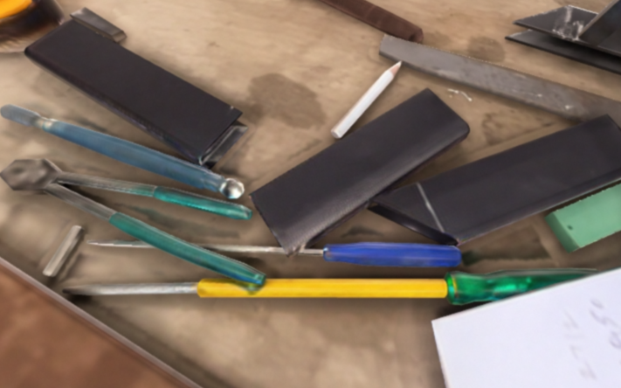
**Question:** is the flat grey metal strip at <549, 91> behind the yellow handled screwdriver at <479, 287> depth-wise
Reply YES or NO.
**Answer:** YES.

**Question:** Is the point at <263, 51> or is the point at <334, 368> the farther one from the camera?
**Answer:** point at <263, 51>

**Question:** Is the point at <486, 285> out past 30 centimeters from the camera? Reply YES or NO.
**Answer:** NO.

**Question:** Please tell me the depth of the point at <439, 223> as seen from the camera. (in cm) Number only.
**Answer:** 17.0

